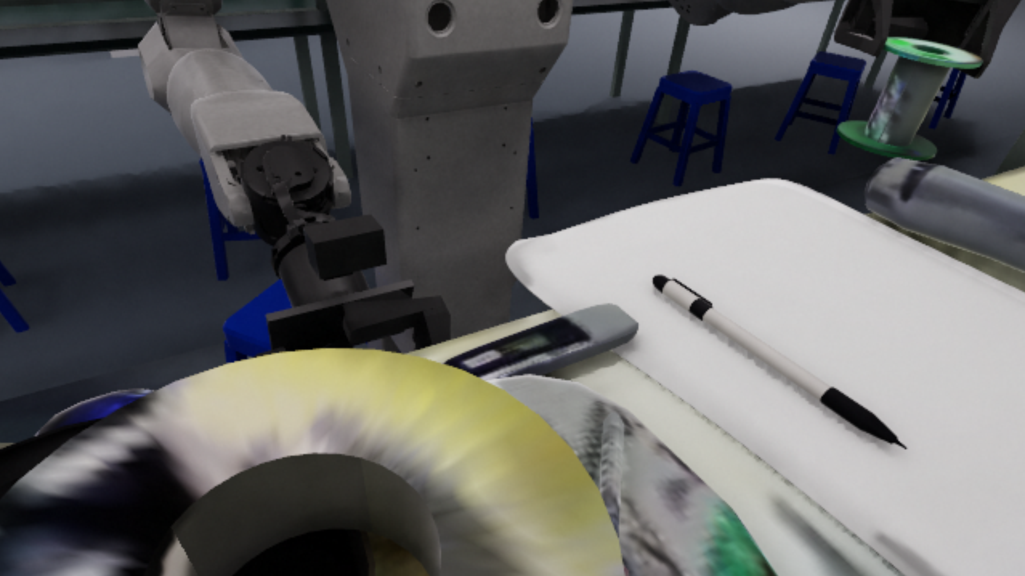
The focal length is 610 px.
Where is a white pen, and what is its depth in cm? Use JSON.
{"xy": [693, 300], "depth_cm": 35.0}
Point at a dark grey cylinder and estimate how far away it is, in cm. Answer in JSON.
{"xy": [950, 202], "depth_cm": 41.1}
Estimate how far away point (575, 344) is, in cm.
31.4
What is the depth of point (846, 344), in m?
0.345
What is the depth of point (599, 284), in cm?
37.5
